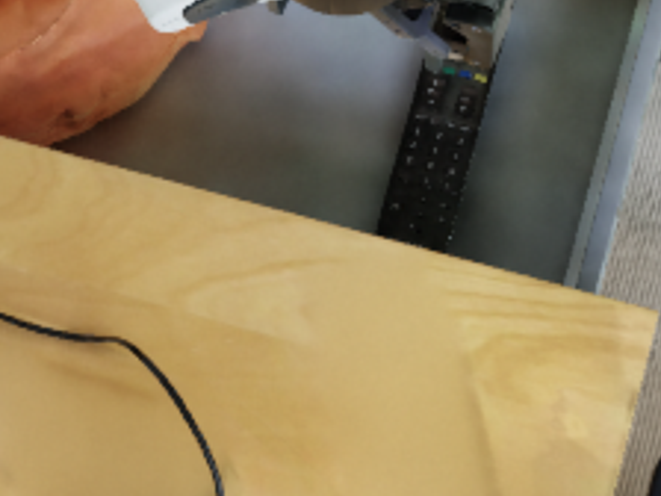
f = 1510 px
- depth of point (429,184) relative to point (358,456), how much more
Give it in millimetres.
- 224 mm
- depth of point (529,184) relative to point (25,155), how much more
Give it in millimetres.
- 211 mm
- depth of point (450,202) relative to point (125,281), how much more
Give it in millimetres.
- 200 mm
